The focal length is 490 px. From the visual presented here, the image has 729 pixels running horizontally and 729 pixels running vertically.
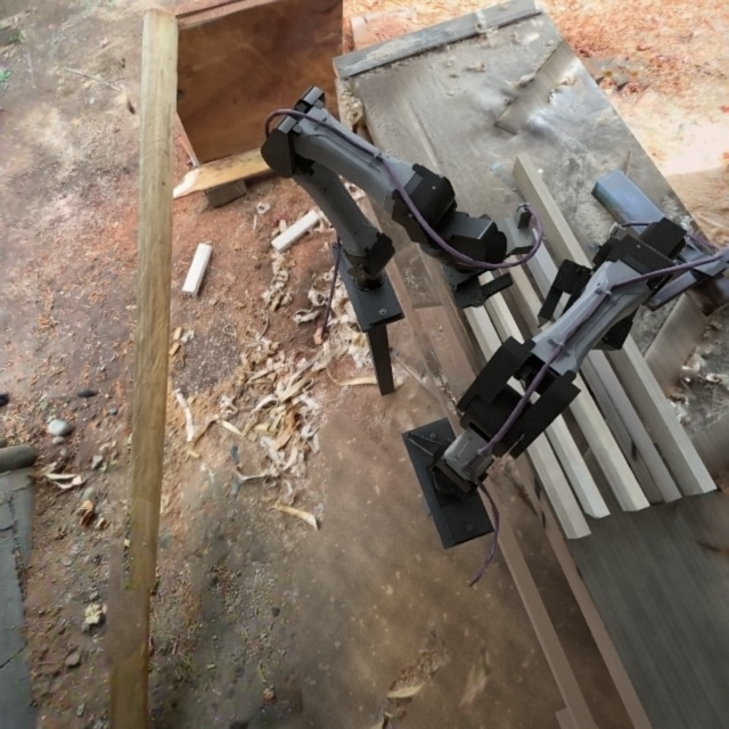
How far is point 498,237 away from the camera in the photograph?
27.56 inches

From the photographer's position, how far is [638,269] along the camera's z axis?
57.5cm

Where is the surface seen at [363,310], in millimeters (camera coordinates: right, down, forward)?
(-1, -115, 1049)

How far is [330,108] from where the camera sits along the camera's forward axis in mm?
2183

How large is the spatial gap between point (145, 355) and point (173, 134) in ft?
2.434

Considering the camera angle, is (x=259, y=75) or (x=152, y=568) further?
(x=259, y=75)

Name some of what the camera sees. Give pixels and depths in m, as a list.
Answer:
- pale wood plank [674, 449]: 0.863 m
- yellow brown pole [154, 161]: 1.578 m

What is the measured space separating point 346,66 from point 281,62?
30.54 inches

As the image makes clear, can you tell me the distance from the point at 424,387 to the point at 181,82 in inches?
56.84

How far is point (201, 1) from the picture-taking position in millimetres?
1681

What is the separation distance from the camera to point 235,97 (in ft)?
6.416

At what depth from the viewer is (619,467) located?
0.853 meters

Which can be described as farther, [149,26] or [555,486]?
[149,26]

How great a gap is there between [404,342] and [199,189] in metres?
1.156

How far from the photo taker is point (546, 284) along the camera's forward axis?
100.1 cm

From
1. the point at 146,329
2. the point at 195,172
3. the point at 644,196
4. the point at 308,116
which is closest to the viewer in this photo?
the point at 308,116

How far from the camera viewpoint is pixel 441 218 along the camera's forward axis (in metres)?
0.735

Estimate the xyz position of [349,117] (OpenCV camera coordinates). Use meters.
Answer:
(-0.040, -0.648, 1.292)
